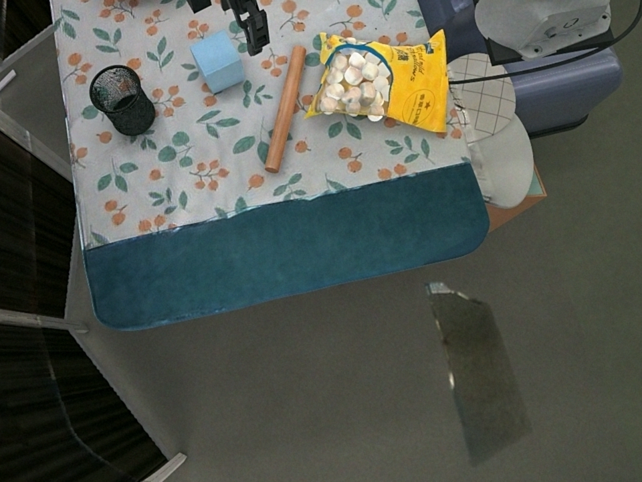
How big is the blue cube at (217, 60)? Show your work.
Actual span ≈ 9.4 cm
Edge pixels: (206, 37), (230, 86)
Span in pixels = sqrt((230 - 206)^2 + (86 - 37)^2) = 55 px
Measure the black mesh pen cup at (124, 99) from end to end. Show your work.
Actual span ≈ 12.8 cm
Edge pixels: (99, 72), (150, 126)
Span in pixels = sqrt((150 - 99)^2 + (126 - 72)^2) = 74 px
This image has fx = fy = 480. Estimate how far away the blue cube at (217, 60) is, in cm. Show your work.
Depth = focal length * actual span / span in pixels = 480 * 9.4 / 55 = 82.0 cm
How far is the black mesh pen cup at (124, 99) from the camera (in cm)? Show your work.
Depth = focal length * actual span / span in pixels = 480 * 12.8 / 74 = 83.0 cm
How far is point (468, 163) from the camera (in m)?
0.82
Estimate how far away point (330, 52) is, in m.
0.84
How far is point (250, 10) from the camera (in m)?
0.64
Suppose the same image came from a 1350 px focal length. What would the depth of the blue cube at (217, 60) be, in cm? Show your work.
Depth = focal length * actual span / span in pixels = 1350 * 9.4 / 55 = 230.7 cm
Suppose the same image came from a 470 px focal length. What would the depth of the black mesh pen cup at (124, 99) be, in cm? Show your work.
Depth = focal length * actual span / span in pixels = 470 * 12.8 / 74 = 81.3 cm
